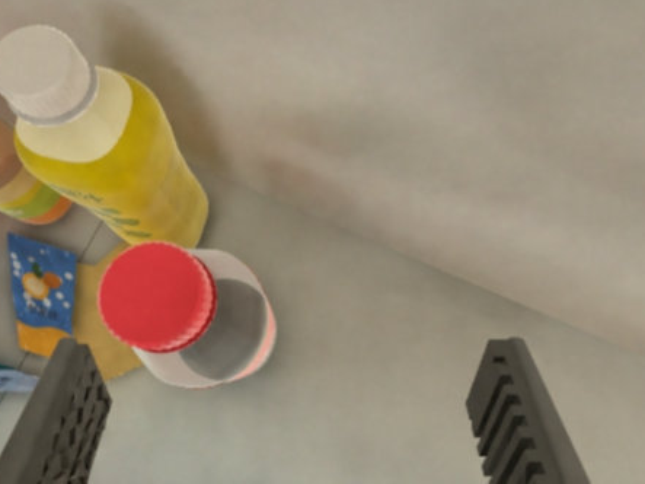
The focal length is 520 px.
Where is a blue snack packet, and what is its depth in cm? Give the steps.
Position in the image: (53, 305)
Endpoints: (41, 242), (41, 355)
Span in pixels = 355 - 242 = 113 px
Actual span ≈ 7.8 cm
Distance from the camera = focal length * actual span / span in pixels = 520 * 7.8 / 113 = 35.9 cm
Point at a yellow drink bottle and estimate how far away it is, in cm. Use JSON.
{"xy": [137, 196], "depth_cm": 24.2}
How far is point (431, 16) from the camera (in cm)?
14.8
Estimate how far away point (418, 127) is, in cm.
20.7
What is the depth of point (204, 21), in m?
0.201
